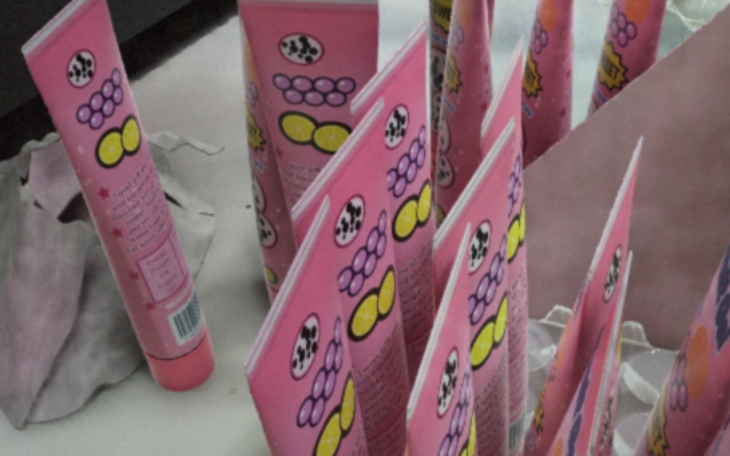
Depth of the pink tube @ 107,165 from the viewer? about 240 mm
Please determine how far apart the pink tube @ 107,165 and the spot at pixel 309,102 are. about 62 mm
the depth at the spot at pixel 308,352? about 144 mm
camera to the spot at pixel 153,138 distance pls about 343 mm
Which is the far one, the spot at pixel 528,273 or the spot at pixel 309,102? the spot at pixel 528,273
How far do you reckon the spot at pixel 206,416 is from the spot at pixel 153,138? about 119 mm
